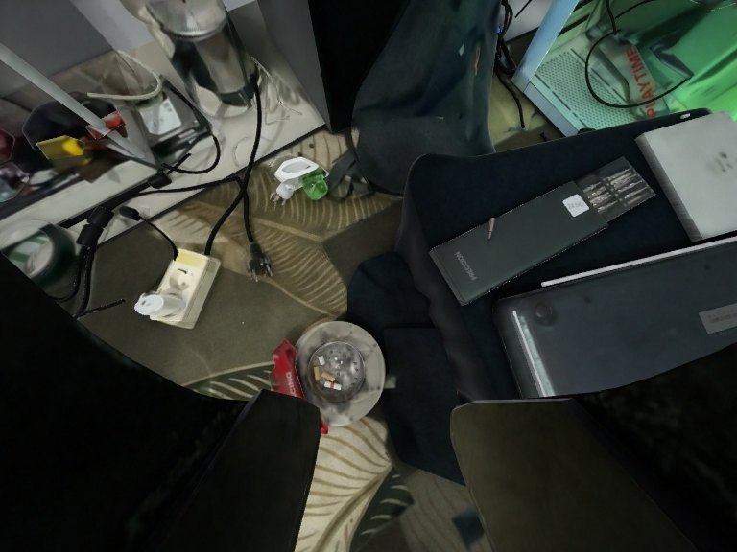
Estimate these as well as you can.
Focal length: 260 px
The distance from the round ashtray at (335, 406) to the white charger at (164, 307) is 0.28 meters.
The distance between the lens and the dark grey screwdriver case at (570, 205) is 0.25 meters.
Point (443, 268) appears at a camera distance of 0.24 meters.
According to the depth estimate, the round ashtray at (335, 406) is 0.36 meters from the camera.
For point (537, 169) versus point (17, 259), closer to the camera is point (537, 169).
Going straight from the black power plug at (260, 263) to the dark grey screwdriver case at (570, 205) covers 0.41 meters.
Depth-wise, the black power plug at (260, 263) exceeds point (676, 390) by 0.39 meters.
